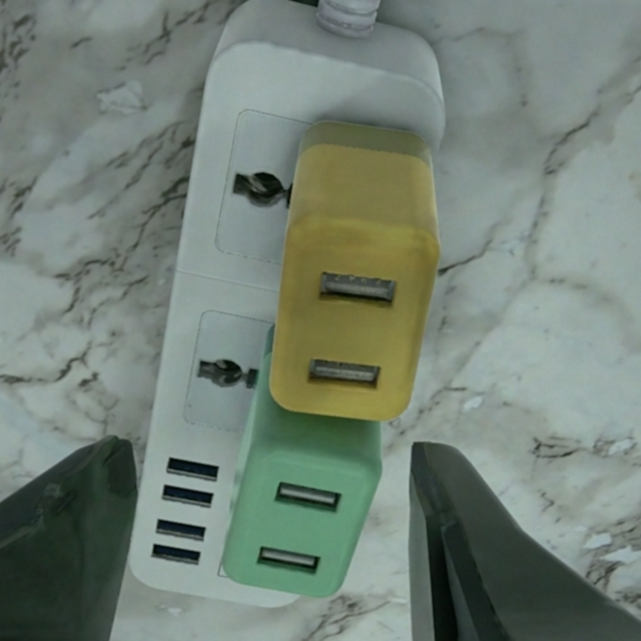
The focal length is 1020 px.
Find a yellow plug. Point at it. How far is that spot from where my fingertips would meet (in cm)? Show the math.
Where the fingertips would meet: pixel (279, 438), depth ~ 14.5 cm
Yellow plug: pixel (386, 234), depth ~ 16.8 cm
Forward = object depth - fingertip depth = 16.8 - 14.5 = 2.3 cm
Right of the fingertips ~ 1.6 cm
Down from the fingertips ~ -3.1 cm
Total distance = sqrt(forward**2 + right**2 + down**2) = sqrt(2.3**2 + 1.6**2 + (-3.1)**2) = 4.2 cm
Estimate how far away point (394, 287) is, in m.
0.174
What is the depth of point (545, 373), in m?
0.278
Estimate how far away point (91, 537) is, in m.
0.127
